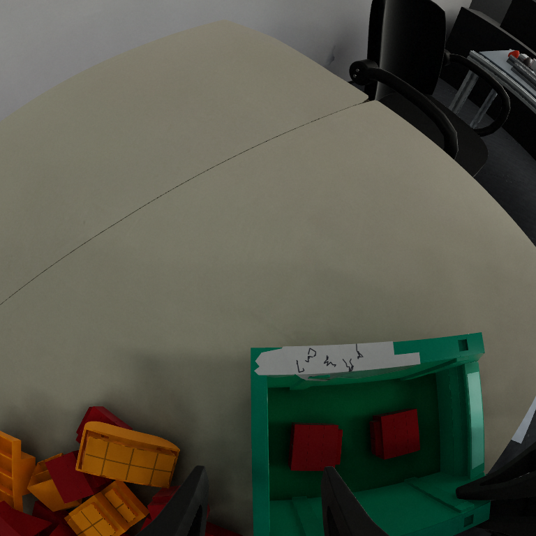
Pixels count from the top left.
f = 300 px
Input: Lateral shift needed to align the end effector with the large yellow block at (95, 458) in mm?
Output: Close to 100mm to the left.
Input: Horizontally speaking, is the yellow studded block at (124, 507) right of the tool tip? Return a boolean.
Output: False
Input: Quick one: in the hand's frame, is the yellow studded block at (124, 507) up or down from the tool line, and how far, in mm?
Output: For the arm to point straight at the yellow studded block at (124, 507), its up/down shift in the gripper's own frame is 86mm down.
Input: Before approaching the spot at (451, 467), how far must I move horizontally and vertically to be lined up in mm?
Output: 138mm to the right and 88mm down, roughly.
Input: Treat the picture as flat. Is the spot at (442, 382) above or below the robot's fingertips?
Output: In the picture, the spot at (442, 382) is above the robot's fingertips.
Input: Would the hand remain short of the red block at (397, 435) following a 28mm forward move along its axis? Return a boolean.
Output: True
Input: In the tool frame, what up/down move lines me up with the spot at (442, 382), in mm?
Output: The up/down offset of the spot at (442, 382) from the tool axis, in the tool frame, is 41mm down.
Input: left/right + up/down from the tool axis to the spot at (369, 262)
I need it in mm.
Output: The move is 88mm to the right and 32mm up.
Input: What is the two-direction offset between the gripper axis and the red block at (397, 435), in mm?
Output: The sideways and vertical offset from the gripper's axis to the red block at (397, 435) is 90mm to the right and 57mm down.
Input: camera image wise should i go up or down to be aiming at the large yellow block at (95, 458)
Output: Looks like down.
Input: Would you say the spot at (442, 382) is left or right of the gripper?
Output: Right, that's it.
